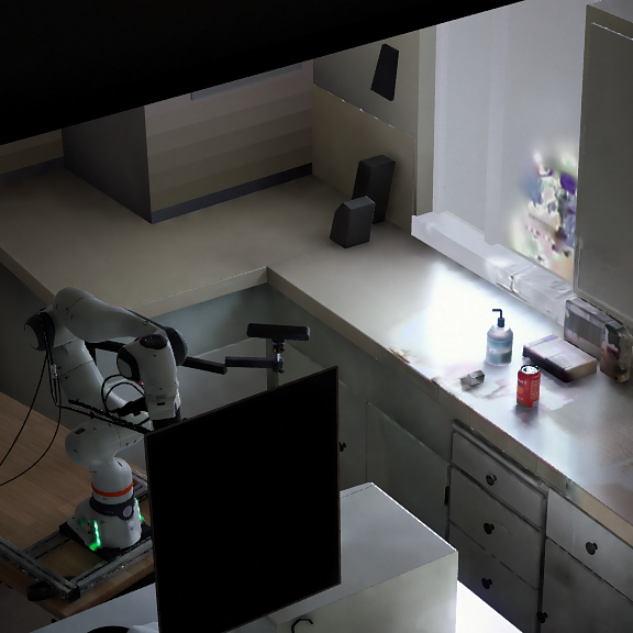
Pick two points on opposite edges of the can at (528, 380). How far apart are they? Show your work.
Real size ≈ 12.5 cm
Opposite edges: (528, 364), (528, 407)
Apparent size = 407 − 364 = 43 px
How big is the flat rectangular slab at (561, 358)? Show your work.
Real size ≈ 21.2 cm
Opposite edges: (531, 341), (588, 375)
Apparent size = √((588 − 531)² + (375 − 341)²) = 66 px
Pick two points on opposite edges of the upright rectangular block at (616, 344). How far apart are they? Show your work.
Real size ≈ 16.9 cm
Opposite edges: (614, 379), (618, 324)
Apparent size = √((618 − 614)² + (379 − 324)²) = 55 px
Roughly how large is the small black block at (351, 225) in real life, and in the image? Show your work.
Real size ≈ 17.7 cm
Opposite edges: (348, 248), (355, 199)
Apparent size = √((355 − 348)² + (248 − 199)²) = 49 px
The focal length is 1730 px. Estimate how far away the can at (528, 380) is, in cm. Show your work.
Distance from the camera = focal length × real size ÷ apparent size = 1730 × 12.5 ÷ 43 = 502.9 cm
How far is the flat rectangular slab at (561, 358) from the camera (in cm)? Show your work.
Distance from the camera = focal length × real size ÷ apparent size = 1730 × 21.2 ÷ 66 = 555.7 cm
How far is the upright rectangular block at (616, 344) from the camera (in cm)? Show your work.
Distance from the camera = focal length × real size ÷ apparent size = 1730 × 16.9 ÷ 55 = 531.6 cm
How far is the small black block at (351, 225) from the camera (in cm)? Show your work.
Distance from the camera = focal length × real size ÷ apparent size = 1730 × 17.7 ÷ 49 = 624.9 cm
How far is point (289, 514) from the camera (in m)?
3.71
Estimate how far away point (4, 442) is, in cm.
535.6
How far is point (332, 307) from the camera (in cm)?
562.4
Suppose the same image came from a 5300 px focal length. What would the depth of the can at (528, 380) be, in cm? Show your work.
Distance from the camera = focal length × real size ÷ apparent size = 5300 × 12.5 ÷ 43 = 1540.7 cm
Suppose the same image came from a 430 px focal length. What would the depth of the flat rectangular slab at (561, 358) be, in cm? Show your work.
Distance from the camera = focal length × real size ÷ apparent size = 430 × 21.2 ÷ 66 = 138.1 cm
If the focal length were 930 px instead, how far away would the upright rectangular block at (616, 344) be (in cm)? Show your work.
Distance from the camera = focal length × real size ÷ apparent size = 930 × 16.9 ÷ 55 = 285.8 cm
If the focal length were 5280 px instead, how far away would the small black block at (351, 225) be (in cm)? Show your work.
Distance from the camera = focal length × real size ÷ apparent size = 5280 × 17.7 ÷ 49 = 1907.3 cm
